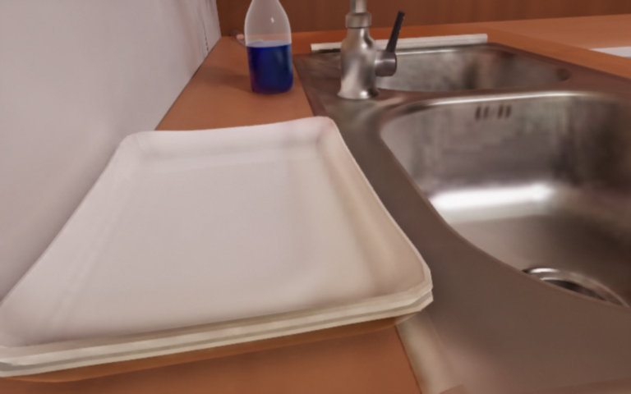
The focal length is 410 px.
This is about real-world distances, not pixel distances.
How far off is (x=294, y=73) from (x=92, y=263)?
52.1 centimetres

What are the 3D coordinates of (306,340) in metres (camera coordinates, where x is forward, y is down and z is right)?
(0.161, 0.056, -0.004)

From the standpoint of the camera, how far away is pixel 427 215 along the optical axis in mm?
256

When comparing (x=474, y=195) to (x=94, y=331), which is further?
(x=474, y=195)

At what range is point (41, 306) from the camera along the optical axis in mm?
169

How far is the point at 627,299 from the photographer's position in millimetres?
400

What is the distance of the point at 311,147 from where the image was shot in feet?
1.097

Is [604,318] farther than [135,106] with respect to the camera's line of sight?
No

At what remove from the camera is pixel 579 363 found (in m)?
0.156

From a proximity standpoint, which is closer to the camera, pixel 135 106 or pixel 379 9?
pixel 135 106

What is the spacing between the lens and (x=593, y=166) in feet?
1.690

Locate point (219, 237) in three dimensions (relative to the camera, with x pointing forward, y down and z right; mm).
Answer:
(223, 22, -52)

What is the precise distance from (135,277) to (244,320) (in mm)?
79

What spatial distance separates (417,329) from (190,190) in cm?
17.3

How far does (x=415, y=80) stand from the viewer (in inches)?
32.36

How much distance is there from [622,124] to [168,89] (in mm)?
548

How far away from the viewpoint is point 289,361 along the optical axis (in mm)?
166

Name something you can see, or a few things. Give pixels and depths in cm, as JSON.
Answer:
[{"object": "long white bar", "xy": [472, 38], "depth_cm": 82.0}, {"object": "square white dish", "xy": [234, 237], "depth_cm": 22.3}]
